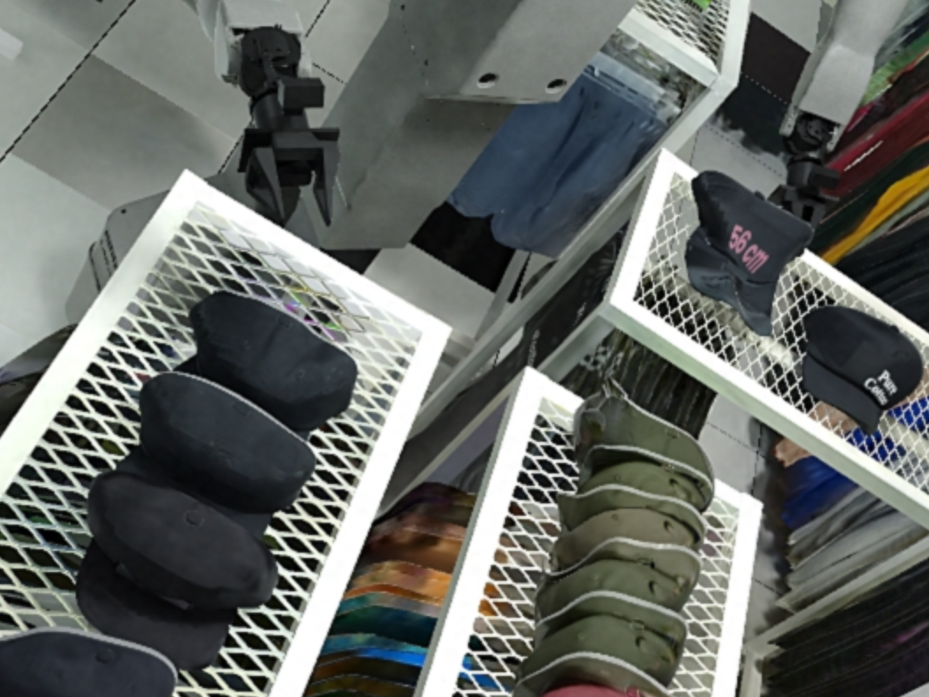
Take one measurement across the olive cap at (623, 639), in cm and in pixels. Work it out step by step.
Real size ≈ 17.5 cm
Edges: (535, 638), (686, 640)
Apparent size = sqrt((686 - 535)^2 + (640 - 638)^2) = 151 px
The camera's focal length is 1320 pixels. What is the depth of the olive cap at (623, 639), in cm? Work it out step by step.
Depth = focal length * real size / apparent size = 1320 * 17.5 / 151 = 153.0 cm
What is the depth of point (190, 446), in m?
1.369
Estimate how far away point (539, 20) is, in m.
1.745
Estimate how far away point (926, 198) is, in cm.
351.1
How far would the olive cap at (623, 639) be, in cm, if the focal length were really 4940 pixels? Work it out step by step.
Depth = focal length * real size / apparent size = 4940 * 17.5 / 151 = 572.5 cm
